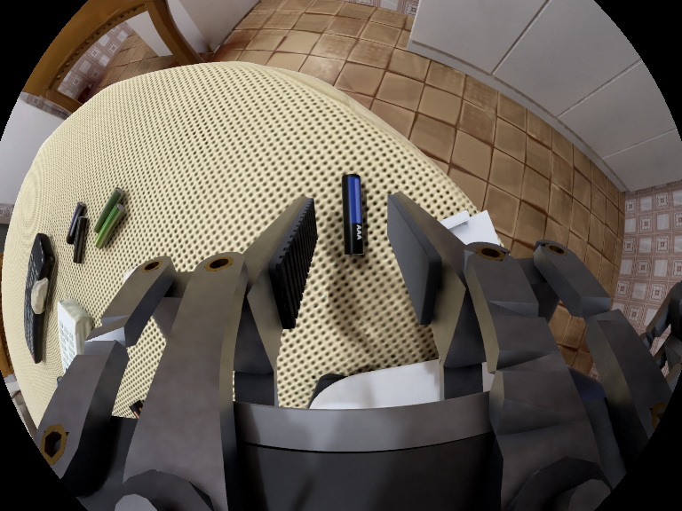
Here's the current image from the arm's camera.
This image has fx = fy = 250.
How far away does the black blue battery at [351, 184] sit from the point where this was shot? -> approx. 12.6 centimeters
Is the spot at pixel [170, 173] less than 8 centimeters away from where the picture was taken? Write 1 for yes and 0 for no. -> 0
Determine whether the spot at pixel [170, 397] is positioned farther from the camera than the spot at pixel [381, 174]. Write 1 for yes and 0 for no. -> 0
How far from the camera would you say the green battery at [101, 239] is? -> approx. 13.3 centimeters
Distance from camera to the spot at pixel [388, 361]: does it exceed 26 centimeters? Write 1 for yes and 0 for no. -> 0
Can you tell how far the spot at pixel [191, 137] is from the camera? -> approx. 14.0 centimeters
